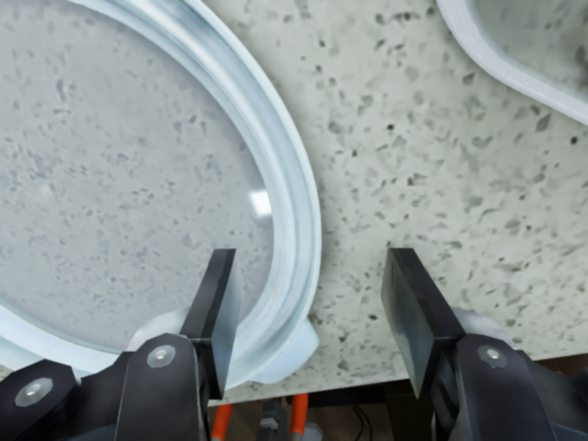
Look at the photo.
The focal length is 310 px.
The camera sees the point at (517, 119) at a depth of 9 cm.
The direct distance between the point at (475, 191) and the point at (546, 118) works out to 3 cm.
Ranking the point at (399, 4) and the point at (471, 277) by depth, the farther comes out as the point at (471, 277).
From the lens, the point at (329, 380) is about 16 cm away.
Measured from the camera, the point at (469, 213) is 11 cm away.
